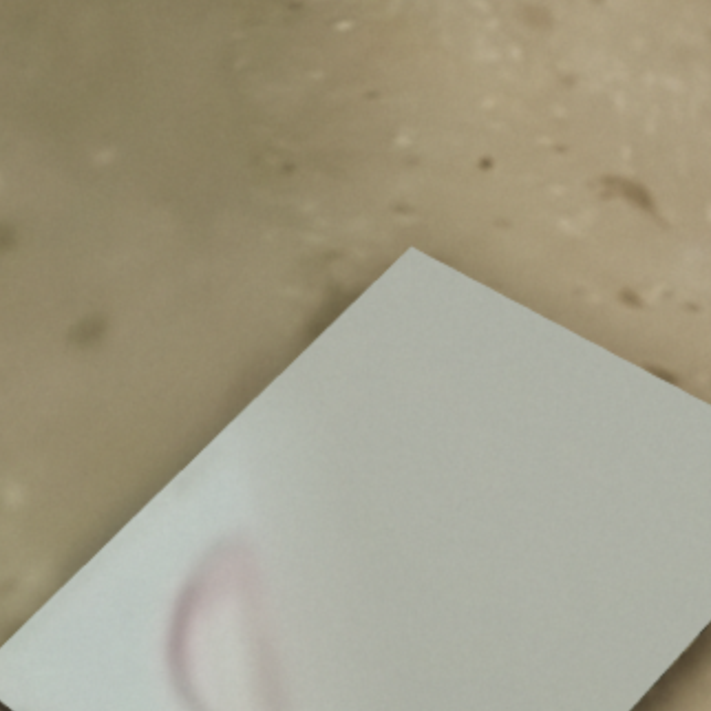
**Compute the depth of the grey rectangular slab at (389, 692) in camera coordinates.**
About 422 mm.

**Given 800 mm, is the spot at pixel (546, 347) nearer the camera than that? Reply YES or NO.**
YES.

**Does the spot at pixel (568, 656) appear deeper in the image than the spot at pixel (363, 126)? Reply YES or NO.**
NO.

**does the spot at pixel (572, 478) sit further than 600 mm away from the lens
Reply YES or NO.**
NO.

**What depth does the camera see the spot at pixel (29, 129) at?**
About 519 mm.

